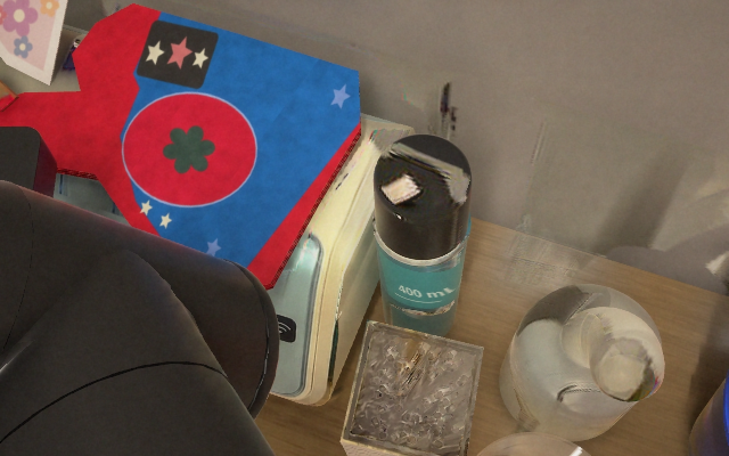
- Which of the two, the surface at (270, 369) or the teal spray can at (418, 285), is further from the camera? Use a full sentence.
- Of the pair the surface at (270, 369) and the teal spray can at (418, 285), the one farther out is the teal spray can at (418, 285).
- Which of the two, the surface at (427, 300) or the surface at (48, 263), is further from the camera? Use a full sentence.
- Of the pair the surface at (427, 300) and the surface at (48, 263), the one farther out is the surface at (427, 300).
- Which of the two, the surface at (188, 371) or the surface at (3, 80), is further from the camera? Use a full sentence.
- Of the pair the surface at (188, 371) and the surface at (3, 80), the one farther out is the surface at (3, 80).
- Quick check: how far is the surface at (48, 263) from the teal spray can at (418, 285)? Use cm. Reply in plain English.
- Straight-line distance, the surface at (48, 263) to the teal spray can at (418, 285): 29.6 centimetres.
- Can you tell if the surface at (188, 133) is more than 20 centimetres away from the camera?
- yes
- distance camera the surface at (351, 402)
Use cm. Use a full sentence.
- The surface at (351, 402) sits 46.1 centimetres from the camera.
- If you measured straight from the surface at (427, 300) to the surface at (188, 371) with a ruler, what would you get? Use cm. Use a full sentence.
- A straight line from the surface at (427, 300) to the surface at (188, 371) would be 30.8 centimetres long.
